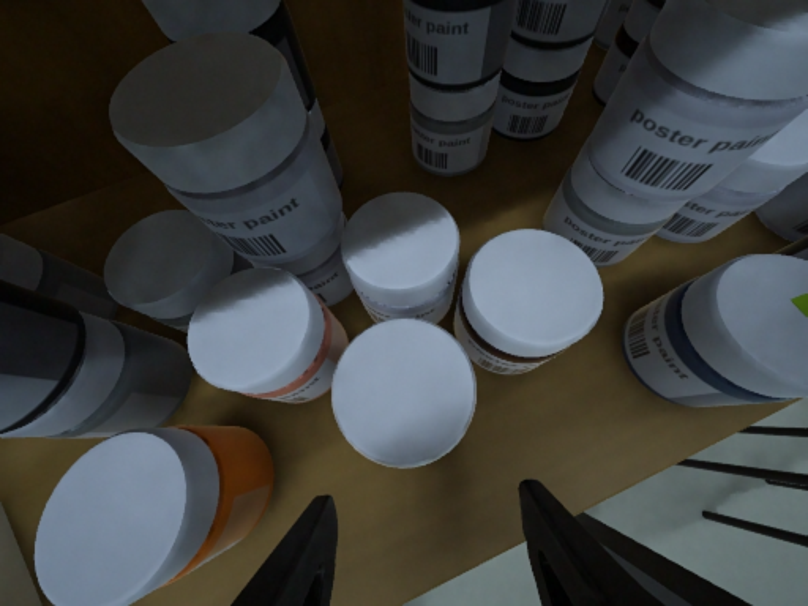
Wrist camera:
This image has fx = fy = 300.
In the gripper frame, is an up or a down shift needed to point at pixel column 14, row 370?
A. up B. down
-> A. up
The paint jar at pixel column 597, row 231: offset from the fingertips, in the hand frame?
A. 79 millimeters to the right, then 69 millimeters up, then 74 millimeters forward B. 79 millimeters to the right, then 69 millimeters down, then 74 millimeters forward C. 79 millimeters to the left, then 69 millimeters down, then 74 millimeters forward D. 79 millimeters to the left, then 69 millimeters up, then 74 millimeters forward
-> A. 79 millimeters to the right, then 69 millimeters up, then 74 millimeters forward
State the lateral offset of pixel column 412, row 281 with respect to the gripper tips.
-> 3 millimeters to the left
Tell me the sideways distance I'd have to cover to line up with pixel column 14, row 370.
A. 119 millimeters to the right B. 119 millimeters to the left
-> B. 119 millimeters to the left
